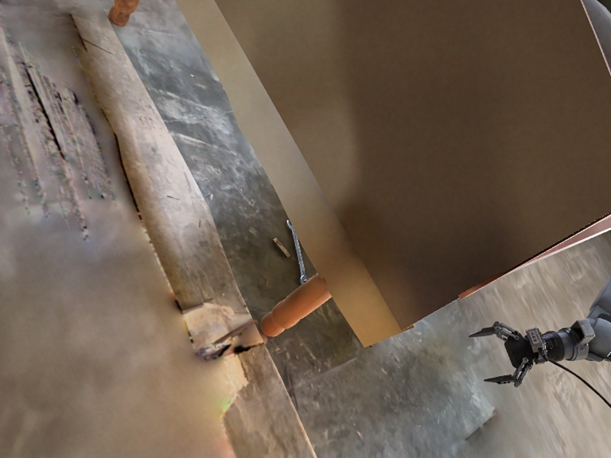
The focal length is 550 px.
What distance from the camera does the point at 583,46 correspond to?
27.95 inches

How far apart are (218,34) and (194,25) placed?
0.08 meters

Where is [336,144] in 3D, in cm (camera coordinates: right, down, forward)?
(5.5, -15.3, 99.0)

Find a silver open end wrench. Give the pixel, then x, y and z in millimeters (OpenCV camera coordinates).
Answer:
(297, 249), at (-19, 52, 1393)

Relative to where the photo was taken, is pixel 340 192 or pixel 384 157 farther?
pixel 340 192

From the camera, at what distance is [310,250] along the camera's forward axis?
1.07 metres

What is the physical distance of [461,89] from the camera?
825mm

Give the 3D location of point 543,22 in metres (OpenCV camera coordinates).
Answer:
(0.321, -0.278, 0.737)

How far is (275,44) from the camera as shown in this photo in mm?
1056

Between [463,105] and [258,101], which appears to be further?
[258,101]

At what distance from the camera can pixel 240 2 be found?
1102mm

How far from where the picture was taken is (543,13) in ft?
2.41

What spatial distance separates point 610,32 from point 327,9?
64.9 centimetres

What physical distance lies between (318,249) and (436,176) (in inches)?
11.23

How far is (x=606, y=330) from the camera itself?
1.21 meters

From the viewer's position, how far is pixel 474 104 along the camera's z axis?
813mm

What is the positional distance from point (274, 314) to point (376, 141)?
1.410 ft

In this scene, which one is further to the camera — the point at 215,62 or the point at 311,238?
the point at 215,62
